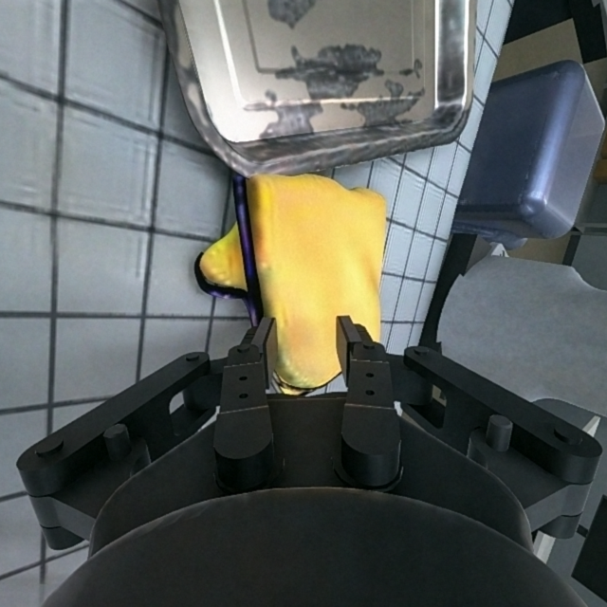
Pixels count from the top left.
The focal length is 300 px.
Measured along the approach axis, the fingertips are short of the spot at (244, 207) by 2.3cm.
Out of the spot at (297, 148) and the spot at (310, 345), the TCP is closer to the spot at (310, 345).
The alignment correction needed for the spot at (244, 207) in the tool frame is 3.4cm to the left and 6.6cm up.
